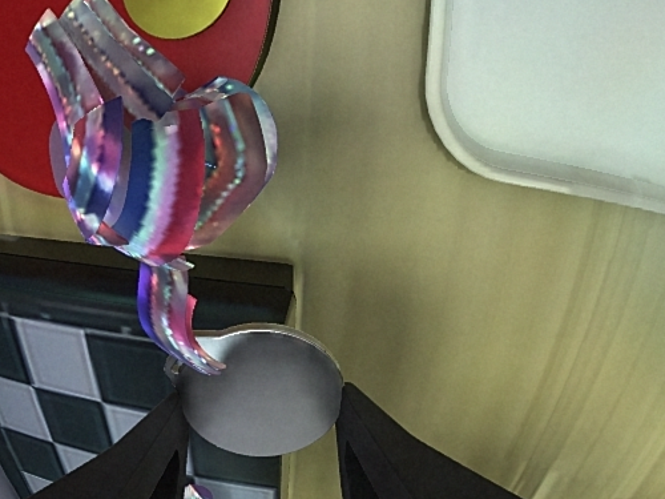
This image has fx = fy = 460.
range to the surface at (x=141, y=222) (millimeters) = 57
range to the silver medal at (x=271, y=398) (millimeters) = 102
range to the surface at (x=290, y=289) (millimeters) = 162
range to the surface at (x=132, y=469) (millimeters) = 63
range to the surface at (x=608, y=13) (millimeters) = 133
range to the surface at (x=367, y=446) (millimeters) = 78
